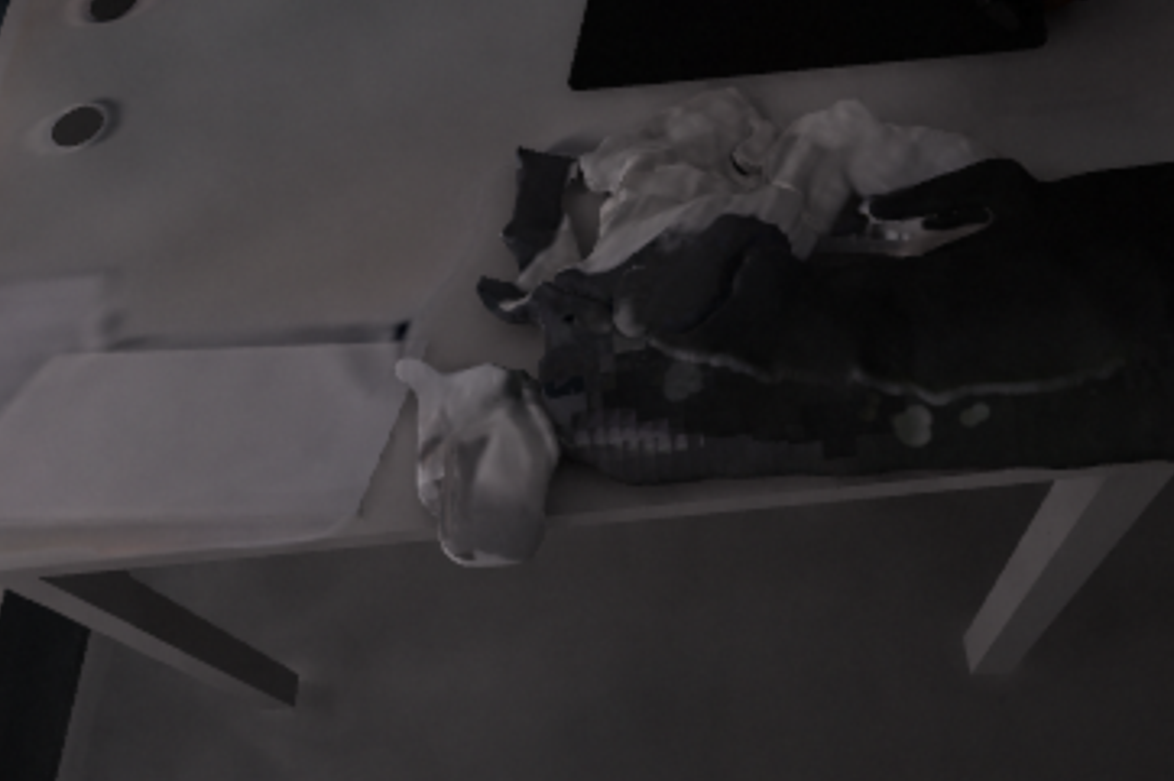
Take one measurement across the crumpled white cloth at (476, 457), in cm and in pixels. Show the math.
Actual span ≈ 10.6 cm
Opposite edges: (418, 469), (557, 443)
Apparent span = √((557 - 418)² + (469 - 443)²) = 141 px
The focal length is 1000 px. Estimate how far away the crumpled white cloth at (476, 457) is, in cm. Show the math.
Distance from the camera = focal length × actual span / apparent span = 1000 × 10.6 / 141 = 75.2 cm
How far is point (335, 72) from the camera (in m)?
1.032
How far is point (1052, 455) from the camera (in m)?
0.686
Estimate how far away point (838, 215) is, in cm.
79.0
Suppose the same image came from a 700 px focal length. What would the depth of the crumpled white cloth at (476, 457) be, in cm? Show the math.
Distance from the camera = focal length × actual span / apparent span = 700 × 10.6 / 141 = 52.6 cm
